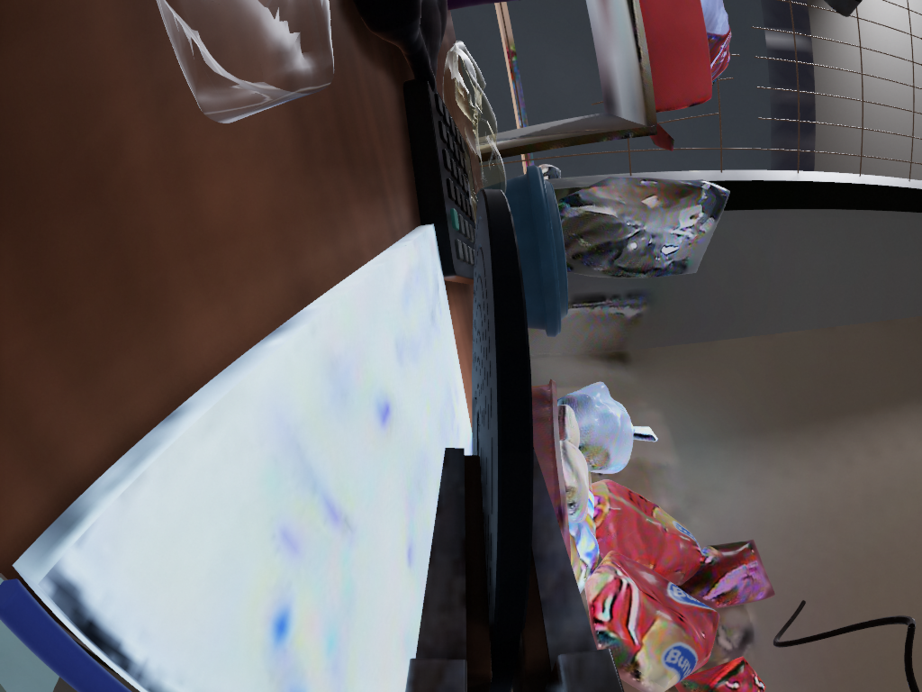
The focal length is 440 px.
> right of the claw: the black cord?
Yes
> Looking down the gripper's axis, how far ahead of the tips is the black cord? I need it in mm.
The black cord is 34 mm ahead.
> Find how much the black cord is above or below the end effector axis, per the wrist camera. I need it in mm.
229 mm down in the tool frame.
